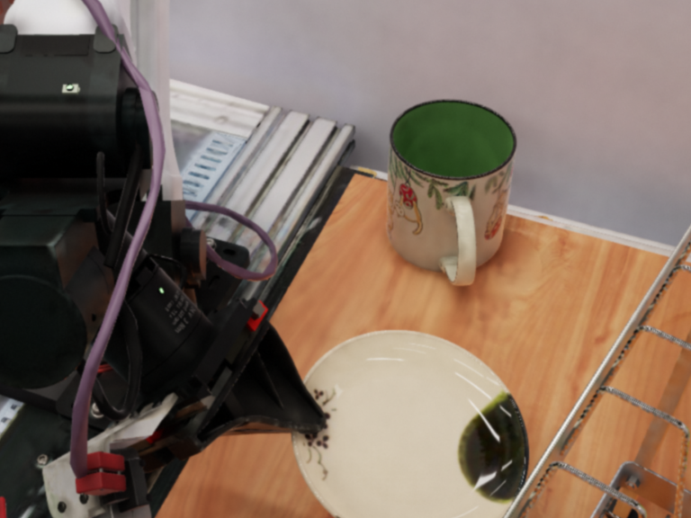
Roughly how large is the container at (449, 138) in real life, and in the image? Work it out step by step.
Real size ≈ 14.7 cm
Edges: (435, 272), (458, 99)
Apparent size = sqrt((458 - 435)^2 + (272 - 99)^2) = 175 px
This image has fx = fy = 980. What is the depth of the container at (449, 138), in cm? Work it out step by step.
Distance from the camera = focal length * real size / apparent size = 980 * 14.7 / 175 = 82.3 cm
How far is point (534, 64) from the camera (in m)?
0.857
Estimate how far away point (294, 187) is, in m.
0.913
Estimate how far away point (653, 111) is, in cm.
84.5
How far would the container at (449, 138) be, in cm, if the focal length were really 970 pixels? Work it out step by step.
Distance from the camera = focal length * real size / apparent size = 970 * 14.7 / 175 = 81.5 cm
